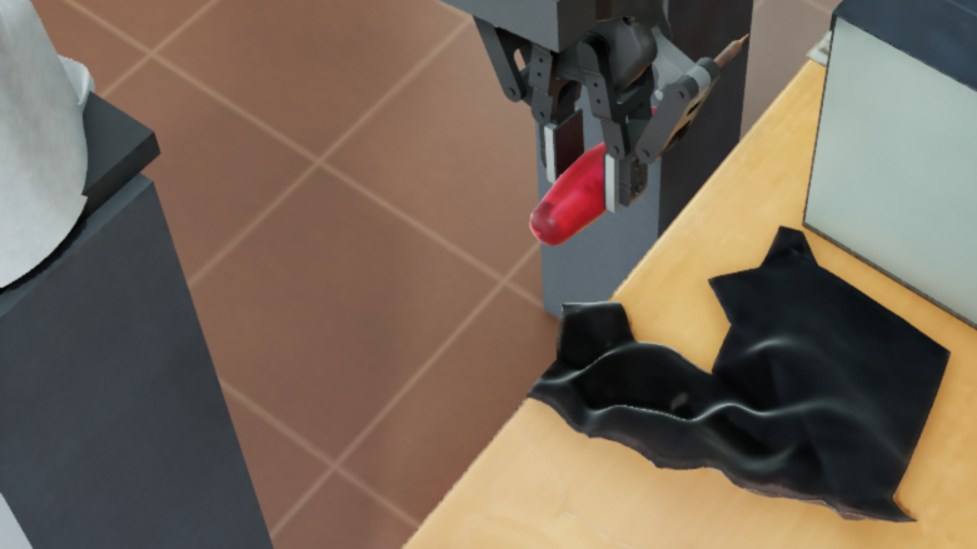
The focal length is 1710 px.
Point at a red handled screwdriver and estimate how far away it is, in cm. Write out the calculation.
Position in the image: (557, 206)
Edge pixels: (558, 178), (598, 218)
Span in the image = √((598 - 558)² + (218 - 178)²) = 57 px
True span ≈ 2.8 cm
Distance = focal length · true span / span in the image = 1710 · 2.8 / 57 = 84.0 cm
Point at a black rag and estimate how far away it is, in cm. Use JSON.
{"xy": [809, 394], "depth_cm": 87.3}
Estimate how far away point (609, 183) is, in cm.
83.1
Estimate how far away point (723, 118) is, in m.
1.588
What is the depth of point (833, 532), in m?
0.858
